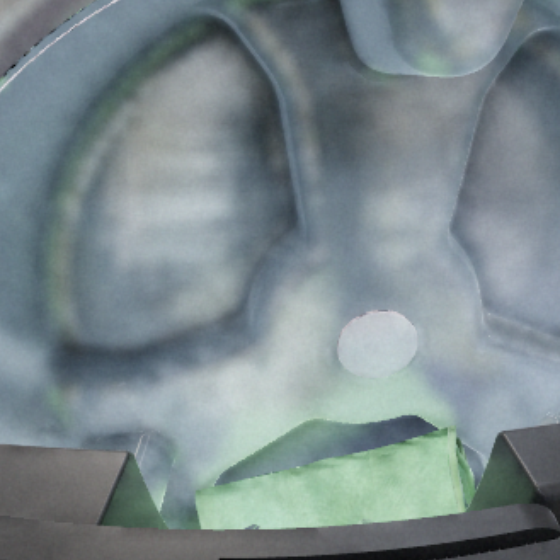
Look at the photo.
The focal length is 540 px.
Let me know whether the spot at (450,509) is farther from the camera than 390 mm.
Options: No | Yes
No
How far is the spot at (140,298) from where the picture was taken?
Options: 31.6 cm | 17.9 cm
17.9 cm
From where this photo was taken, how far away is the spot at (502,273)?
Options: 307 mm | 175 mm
175 mm
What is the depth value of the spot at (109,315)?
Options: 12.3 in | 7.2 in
7.2 in
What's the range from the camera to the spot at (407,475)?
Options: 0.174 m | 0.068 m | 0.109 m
0.174 m
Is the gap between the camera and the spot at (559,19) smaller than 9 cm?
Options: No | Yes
No
